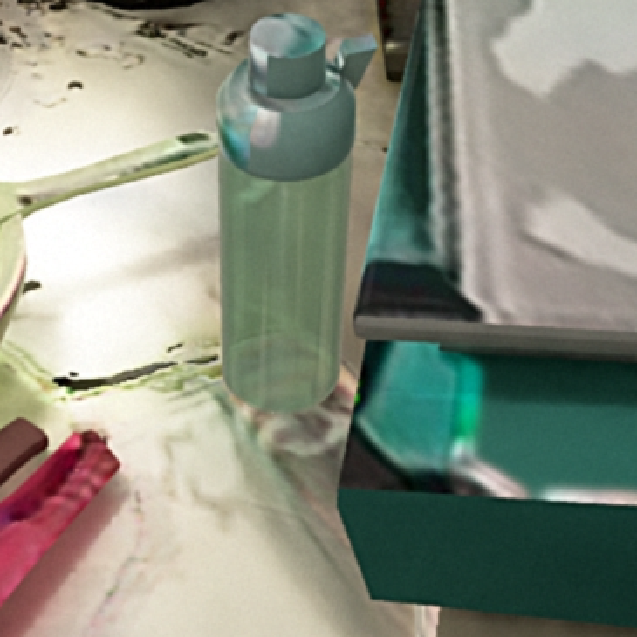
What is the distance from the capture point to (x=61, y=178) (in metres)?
0.868

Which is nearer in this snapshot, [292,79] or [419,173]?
[419,173]

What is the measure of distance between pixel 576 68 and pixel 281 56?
138 millimetres

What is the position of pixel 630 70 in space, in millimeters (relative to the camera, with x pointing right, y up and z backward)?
(145, 115, -723)

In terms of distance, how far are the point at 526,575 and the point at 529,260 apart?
12.5 centimetres

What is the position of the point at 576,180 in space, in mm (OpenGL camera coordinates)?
(111, 59, -670)

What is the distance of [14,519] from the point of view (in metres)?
0.786

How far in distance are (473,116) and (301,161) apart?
0.088 m

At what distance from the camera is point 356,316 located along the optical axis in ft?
2.028

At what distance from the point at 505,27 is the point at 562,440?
0.728ft

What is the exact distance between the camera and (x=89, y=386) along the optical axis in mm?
882

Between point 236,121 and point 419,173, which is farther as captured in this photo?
point 236,121

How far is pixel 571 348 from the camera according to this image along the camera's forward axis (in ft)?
2.028

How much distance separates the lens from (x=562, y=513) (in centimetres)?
61.6

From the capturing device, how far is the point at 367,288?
2.053 ft

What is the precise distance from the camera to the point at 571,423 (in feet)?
2.095

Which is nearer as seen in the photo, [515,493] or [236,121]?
[515,493]
